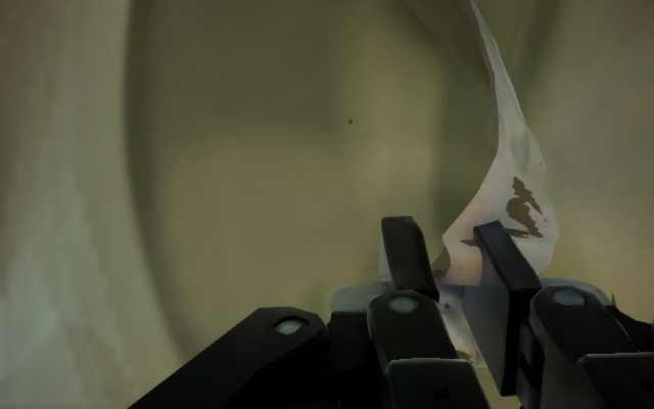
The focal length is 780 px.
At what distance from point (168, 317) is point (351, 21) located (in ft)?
0.412

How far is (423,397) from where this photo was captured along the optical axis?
95 mm

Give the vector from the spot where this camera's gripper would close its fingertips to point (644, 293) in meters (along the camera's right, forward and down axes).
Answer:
(0.069, 0.057, 0.015)

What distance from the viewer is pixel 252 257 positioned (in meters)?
0.289

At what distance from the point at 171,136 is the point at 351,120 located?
0.211ft

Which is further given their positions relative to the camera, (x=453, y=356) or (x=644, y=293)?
(x=644, y=293)

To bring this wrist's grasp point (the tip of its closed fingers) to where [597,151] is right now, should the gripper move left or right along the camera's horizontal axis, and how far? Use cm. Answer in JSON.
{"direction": "right", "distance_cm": 6.1}

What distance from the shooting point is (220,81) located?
0.263 meters

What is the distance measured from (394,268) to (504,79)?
67 mm

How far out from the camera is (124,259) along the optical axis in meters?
0.241

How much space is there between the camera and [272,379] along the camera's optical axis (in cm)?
10.9

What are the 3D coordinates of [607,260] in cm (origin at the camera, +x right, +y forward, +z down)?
(8.8, 24.5, 1.8)

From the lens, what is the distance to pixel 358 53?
269 mm

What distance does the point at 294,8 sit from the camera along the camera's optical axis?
0.259 m

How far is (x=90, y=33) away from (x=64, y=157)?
3.0cm

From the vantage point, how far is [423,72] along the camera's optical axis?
27.6 centimetres

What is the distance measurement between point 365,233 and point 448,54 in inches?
2.86

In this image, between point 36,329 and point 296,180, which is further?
point 296,180

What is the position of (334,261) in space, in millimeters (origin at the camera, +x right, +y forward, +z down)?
(3, 296, 22)

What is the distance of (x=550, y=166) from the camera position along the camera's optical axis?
0.893 ft

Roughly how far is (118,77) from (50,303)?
0.322ft

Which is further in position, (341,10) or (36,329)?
(341,10)

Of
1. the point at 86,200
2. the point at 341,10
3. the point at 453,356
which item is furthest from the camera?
the point at 341,10

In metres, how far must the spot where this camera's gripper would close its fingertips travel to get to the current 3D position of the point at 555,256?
0.126

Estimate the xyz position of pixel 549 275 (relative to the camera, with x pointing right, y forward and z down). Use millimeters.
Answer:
(82, 288, 26)

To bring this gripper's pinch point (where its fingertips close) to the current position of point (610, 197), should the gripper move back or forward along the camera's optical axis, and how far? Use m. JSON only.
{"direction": "forward", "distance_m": 0.067}

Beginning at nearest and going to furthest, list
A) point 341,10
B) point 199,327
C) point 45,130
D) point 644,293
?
point 45,130
point 644,293
point 341,10
point 199,327
